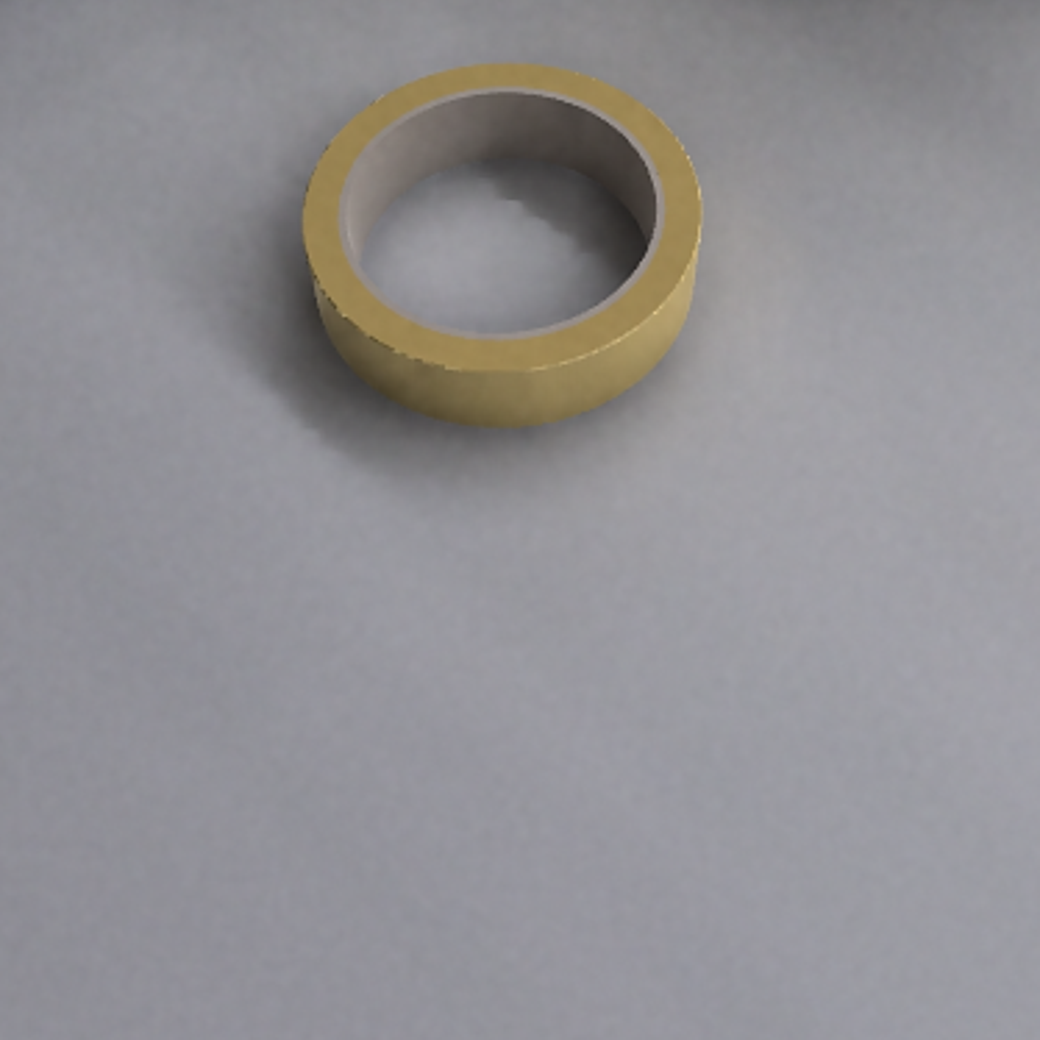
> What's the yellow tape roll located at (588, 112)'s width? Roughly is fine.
9 centimeters
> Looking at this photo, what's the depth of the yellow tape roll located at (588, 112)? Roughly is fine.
36 centimeters
